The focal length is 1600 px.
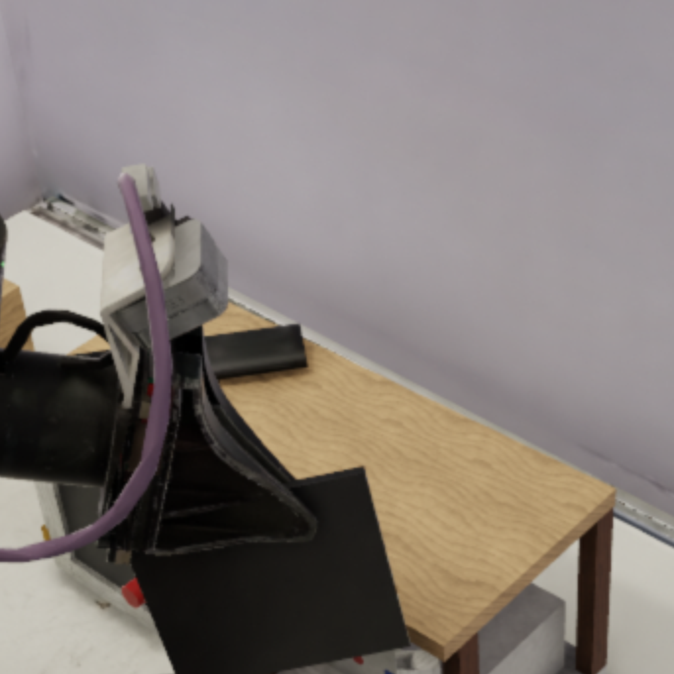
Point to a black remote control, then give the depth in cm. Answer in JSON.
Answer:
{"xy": [238, 356], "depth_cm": 98.8}

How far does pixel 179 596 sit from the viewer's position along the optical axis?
0.772 metres

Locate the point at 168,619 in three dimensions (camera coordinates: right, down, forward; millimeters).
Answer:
(-83, 140, 781)

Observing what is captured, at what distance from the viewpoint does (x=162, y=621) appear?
781 mm

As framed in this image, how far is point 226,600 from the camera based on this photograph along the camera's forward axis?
77.6 centimetres

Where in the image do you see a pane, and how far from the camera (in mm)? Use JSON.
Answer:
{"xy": [219, 596], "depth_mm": 774}

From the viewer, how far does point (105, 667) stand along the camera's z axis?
1.020 m

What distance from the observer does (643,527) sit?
3.660 ft

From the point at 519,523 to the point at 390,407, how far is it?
0.126m

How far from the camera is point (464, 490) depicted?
2.935 ft

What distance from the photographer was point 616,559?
106.6cm

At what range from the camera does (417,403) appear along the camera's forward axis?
0.960 m

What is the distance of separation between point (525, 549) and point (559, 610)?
101 millimetres

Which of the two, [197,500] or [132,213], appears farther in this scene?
[197,500]

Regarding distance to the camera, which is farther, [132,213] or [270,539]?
[270,539]

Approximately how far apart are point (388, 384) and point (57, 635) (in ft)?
0.926

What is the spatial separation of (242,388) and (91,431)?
30.9 centimetres

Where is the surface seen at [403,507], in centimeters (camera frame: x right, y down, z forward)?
(3.7, 9.5, 88.6)
